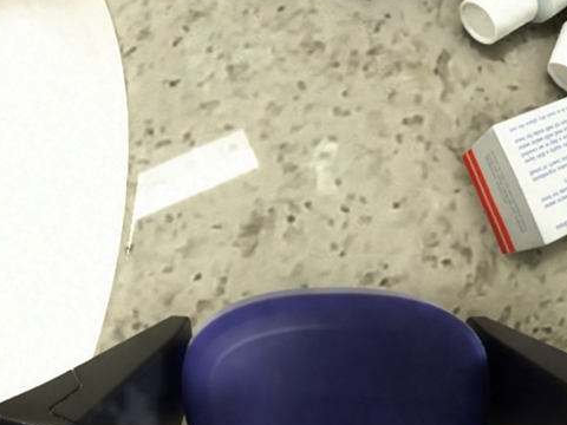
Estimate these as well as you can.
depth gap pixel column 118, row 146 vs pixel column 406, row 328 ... 6.4 inches.
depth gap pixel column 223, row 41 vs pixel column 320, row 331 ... 3.2 inches.
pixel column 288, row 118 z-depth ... 6.4 inches.
